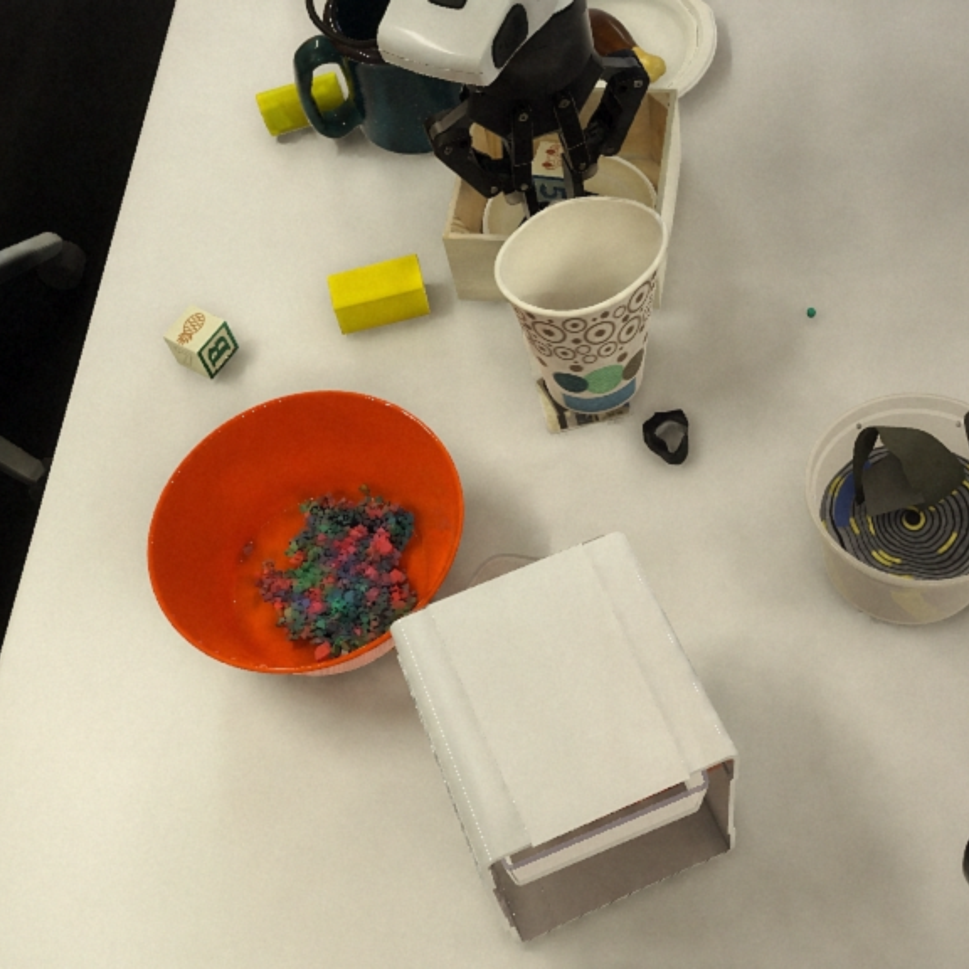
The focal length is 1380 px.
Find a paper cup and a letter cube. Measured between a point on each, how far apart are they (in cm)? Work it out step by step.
Paper cup: at (603, 271), depth ≈ 81.9 cm
Letter cube: at (185, 338), depth ≈ 87.7 cm
Offset across the image ≈ 26.3 cm
Depth offset = 87.7 − 81.9 = 5.8 cm
Distance = √(offset across the image² + depth offset²) = √(26.3² + 5.8²) = 26.9 cm
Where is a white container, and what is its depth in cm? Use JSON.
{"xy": [598, 690], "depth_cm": 59.6}
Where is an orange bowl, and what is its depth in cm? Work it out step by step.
Location: (216, 532)
Edge pixels: (211, 657), (398, 407)
Size in pixels = √((398 − 211)² + (657 − 407)²) = 312 px
Physical size ≈ 17.5 cm
Distance = focal length × physical size / size in pixels = 1380 × 17.5 / 312 = 77.4 cm
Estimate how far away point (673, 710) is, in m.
0.59
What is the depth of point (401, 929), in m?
0.69
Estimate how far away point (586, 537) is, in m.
0.80
